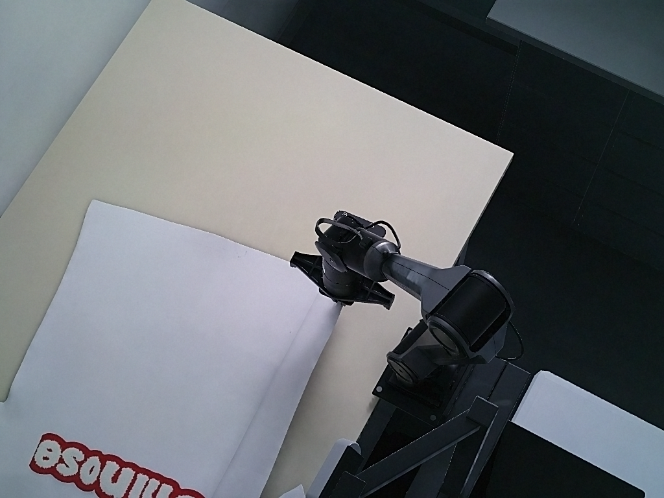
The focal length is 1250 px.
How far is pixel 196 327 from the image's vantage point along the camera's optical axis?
6.563 ft

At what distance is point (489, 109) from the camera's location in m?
2.98

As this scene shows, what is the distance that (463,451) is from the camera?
1.61 metres

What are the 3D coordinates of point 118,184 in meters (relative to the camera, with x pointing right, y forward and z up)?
(-0.359, 2.101, 0.108)

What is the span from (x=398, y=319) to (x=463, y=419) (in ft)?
1.81

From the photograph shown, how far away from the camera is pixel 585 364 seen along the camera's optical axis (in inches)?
108.23

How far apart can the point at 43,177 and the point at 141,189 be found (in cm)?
16.7

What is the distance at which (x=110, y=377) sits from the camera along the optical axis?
6.482 feet

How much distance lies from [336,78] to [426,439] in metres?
0.89

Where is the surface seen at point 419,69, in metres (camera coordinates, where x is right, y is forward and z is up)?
(0.213, 3.026, 0.434)

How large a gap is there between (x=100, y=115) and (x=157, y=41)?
0.557 feet

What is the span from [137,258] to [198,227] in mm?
113

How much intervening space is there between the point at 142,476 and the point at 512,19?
1021 millimetres

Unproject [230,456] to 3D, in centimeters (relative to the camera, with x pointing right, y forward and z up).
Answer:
(-15.5, 191.4, -31.8)

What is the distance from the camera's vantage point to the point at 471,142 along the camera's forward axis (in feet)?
6.95

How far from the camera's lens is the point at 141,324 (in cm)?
200.7

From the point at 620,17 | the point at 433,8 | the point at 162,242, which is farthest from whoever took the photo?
the point at 433,8

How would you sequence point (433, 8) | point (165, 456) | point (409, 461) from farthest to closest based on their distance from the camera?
point (433, 8), point (165, 456), point (409, 461)

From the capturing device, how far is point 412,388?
6.247 feet

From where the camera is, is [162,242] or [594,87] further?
[594,87]

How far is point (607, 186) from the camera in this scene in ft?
8.45

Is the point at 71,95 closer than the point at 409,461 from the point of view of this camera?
No

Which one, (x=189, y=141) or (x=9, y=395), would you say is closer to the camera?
(x=9, y=395)
